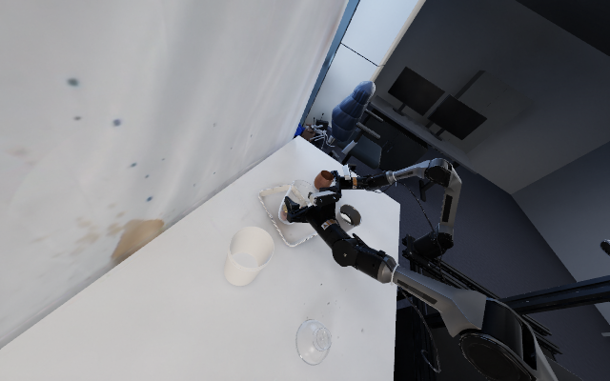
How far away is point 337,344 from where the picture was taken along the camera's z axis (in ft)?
1.582

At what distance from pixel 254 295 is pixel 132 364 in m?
0.231

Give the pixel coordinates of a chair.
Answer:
[344, 111]

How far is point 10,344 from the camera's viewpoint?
29.5 cm

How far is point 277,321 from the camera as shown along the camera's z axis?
0.460m

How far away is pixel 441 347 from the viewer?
61.9 centimetres

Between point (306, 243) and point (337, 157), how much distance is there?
1.896m

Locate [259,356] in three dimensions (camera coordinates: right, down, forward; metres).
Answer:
(-0.099, 0.364, 0.405)

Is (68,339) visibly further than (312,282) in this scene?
No

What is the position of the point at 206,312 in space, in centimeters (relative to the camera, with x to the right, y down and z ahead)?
(-22.1, 27.5, 41.6)

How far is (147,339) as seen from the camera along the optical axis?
35.6 centimetres

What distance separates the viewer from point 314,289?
549 millimetres

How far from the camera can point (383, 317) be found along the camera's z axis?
58.1 cm

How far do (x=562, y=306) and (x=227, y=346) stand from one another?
2.458 feet

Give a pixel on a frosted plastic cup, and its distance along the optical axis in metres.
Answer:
(244, 250), 0.526 metres

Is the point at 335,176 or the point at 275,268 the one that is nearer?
the point at 275,268

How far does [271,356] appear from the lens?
0.413m

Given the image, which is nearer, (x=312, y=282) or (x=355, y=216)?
(x=312, y=282)

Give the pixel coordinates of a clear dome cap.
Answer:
[304, 342]

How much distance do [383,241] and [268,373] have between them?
612mm
